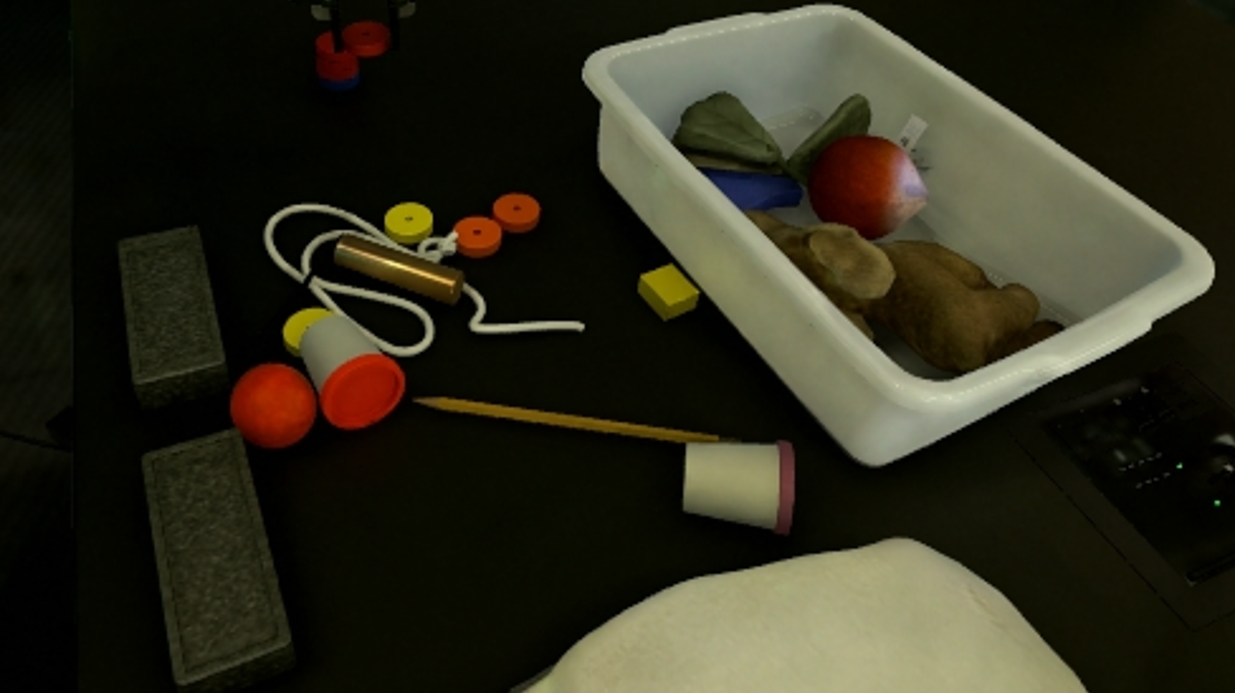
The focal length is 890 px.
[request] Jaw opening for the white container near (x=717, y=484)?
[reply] 4.9 cm
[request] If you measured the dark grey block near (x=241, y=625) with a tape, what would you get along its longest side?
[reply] 12.8 cm
